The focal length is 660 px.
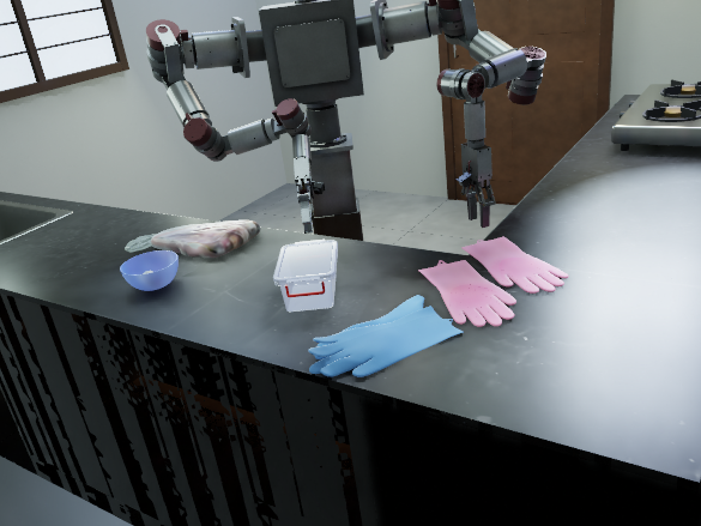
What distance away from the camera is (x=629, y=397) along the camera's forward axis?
1123 mm

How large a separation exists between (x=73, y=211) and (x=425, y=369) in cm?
173.3

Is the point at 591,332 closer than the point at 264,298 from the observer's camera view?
Yes

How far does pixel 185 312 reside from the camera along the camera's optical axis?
161.1 centimetres

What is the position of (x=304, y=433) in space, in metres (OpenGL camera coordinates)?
(-0.097, -0.362, -1.394)

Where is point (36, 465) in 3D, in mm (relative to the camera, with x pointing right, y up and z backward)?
(-1128, -727, -2345)

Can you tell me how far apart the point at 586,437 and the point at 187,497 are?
1190mm

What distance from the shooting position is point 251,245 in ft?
6.400

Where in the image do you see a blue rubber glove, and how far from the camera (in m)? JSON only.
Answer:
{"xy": [425, 324], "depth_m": 1.410}

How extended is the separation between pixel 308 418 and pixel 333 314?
256 millimetres

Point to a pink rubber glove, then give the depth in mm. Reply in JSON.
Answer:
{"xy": [458, 298], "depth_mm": 1491}

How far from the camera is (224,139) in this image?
1910 millimetres

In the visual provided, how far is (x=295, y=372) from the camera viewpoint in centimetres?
134.8

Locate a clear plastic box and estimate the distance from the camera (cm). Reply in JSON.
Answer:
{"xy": [307, 296], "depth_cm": 152.0}

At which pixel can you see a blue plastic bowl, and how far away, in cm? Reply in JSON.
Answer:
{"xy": [134, 276], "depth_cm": 168.0}

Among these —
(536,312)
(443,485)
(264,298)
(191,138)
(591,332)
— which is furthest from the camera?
(191,138)

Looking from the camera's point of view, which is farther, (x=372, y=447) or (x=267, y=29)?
(x=267, y=29)

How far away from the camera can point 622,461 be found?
0.993 m

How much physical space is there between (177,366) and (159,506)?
2.065 feet

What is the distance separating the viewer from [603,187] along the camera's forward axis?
2.019 m

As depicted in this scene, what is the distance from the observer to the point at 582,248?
1.658 m
